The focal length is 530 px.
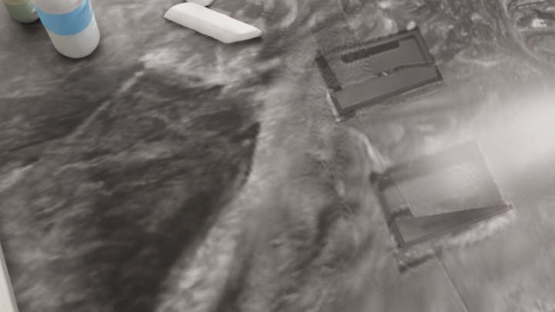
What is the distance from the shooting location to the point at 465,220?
3.123ft

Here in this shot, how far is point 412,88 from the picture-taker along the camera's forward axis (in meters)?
1.013

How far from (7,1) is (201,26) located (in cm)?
31.7

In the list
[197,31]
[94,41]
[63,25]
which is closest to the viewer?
[63,25]

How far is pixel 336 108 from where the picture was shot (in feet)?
3.216

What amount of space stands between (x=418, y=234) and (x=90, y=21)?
2.143 feet

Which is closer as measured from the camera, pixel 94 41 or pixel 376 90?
pixel 94 41

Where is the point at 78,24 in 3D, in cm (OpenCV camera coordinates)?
(-30.8, -20.4, 83.0)

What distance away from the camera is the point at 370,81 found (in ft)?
3.303

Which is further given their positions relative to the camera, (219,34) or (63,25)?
(219,34)

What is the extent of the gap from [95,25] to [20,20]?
14.2cm

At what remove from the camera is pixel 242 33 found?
964mm

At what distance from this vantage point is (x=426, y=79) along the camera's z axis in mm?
1024

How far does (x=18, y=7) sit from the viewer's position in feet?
2.904

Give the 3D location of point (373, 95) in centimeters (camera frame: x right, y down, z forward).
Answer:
(18.0, -11.3, 99.8)

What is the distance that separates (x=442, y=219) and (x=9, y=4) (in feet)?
2.694

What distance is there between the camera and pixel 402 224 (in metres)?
0.934
